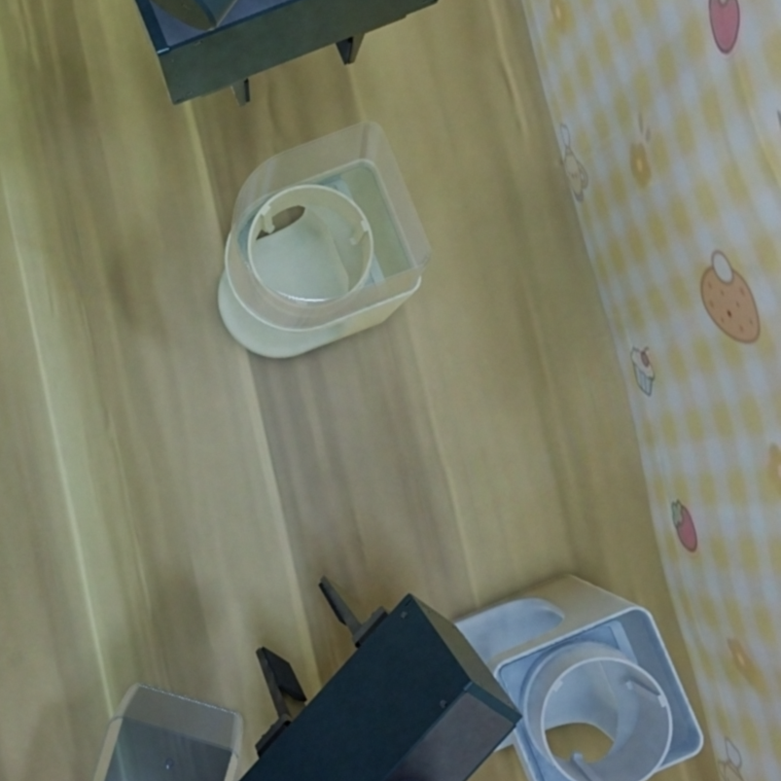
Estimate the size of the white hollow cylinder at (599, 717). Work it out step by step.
Physical size ≈ 8.6 cm
Endpoints: (553, 764), (646, 672)
Size in the image = √((646 - 553)² + (764 - 672)²) = 131 px
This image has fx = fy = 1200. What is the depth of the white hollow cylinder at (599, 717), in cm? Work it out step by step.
Distance = focal length × physical size / size in the image = 1200 × 8.6 / 131 = 78.8 cm
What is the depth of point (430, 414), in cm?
100.0
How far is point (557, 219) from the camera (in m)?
1.020
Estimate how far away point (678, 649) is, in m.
0.981
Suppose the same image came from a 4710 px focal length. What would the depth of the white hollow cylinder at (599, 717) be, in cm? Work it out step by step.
Distance = focal length × physical size / size in the image = 4710 × 8.6 / 131 = 309.2 cm
